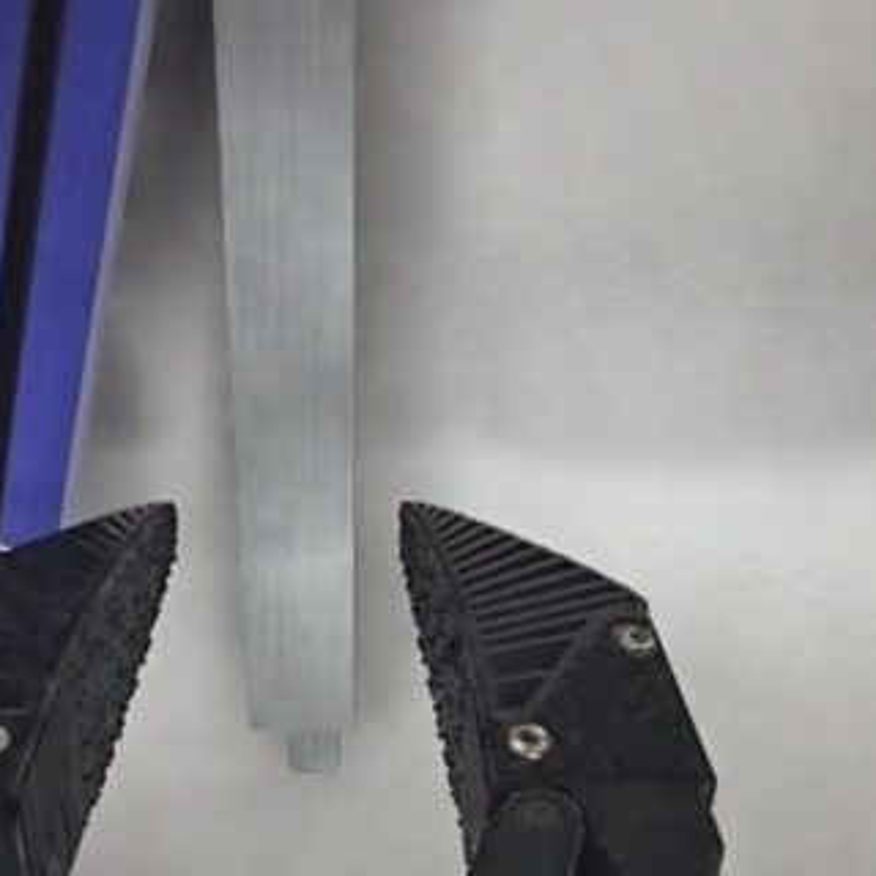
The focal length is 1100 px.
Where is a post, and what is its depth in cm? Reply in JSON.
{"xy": [275, 69], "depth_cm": 15.9}
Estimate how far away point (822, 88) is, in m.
0.179
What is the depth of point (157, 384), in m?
0.202
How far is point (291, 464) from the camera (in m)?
0.186
